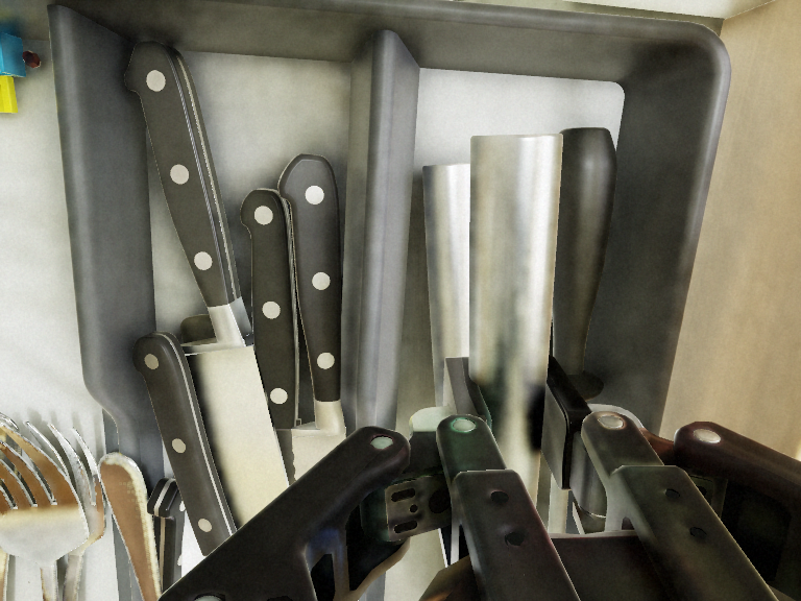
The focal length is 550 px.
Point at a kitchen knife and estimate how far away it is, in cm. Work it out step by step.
Pixel: (175, 429)
Endpoints: (165, 448), (206, 434)
Size in pixels = √((206 − 165)² + (448 − 434)²) = 43 px
Actual size ≈ 1.8 cm
Distance from the camera = focal length × actual size / size in pixels = 550 × 1.8 / 43 = 23.0 cm
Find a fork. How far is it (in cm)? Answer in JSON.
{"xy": [99, 522], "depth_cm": 26.1}
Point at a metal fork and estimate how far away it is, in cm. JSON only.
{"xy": [44, 525], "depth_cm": 25.8}
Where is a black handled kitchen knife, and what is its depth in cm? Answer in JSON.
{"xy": [315, 257], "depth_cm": 21.4}
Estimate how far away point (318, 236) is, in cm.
21.2
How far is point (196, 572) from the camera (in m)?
0.081
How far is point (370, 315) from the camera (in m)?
0.207
